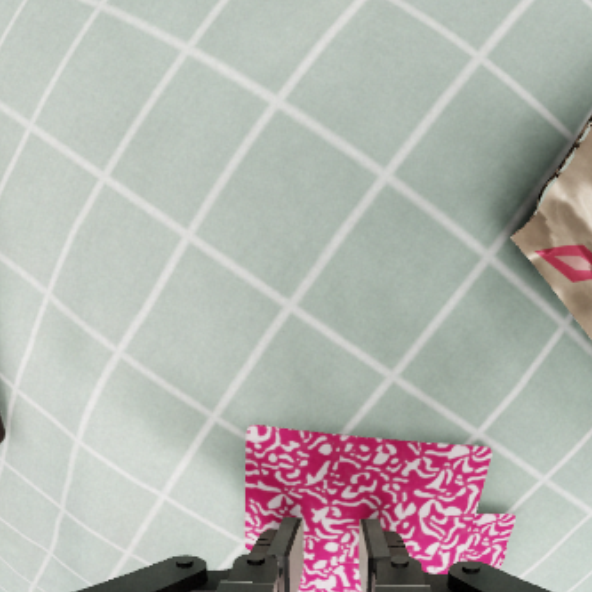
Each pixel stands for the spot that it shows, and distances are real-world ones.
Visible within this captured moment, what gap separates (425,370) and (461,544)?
0.075m

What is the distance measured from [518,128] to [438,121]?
0.98 inches

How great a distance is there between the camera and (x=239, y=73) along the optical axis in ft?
0.381

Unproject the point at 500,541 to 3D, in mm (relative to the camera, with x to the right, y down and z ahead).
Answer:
(80, 96, 135)

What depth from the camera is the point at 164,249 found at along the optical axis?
5.15 inches

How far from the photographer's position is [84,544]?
0.552 ft

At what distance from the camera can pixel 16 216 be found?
0.134 meters

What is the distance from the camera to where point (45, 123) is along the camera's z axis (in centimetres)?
12.6

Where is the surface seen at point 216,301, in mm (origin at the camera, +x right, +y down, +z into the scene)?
(-25, 1, 132)

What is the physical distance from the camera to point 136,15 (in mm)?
115

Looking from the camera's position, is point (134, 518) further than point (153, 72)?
Yes

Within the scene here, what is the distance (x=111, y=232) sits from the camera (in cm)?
13.2

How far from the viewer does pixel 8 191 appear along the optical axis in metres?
0.132

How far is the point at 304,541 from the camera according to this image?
14.1 cm

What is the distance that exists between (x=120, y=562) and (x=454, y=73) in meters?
0.242

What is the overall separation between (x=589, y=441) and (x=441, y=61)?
142 mm

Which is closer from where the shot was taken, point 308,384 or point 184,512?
point 308,384

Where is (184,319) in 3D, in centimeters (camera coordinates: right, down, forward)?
(-3.6, 0.7, 13.5)

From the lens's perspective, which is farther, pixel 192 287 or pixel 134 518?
pixel 134 518

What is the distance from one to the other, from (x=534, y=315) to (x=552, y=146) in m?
0.054
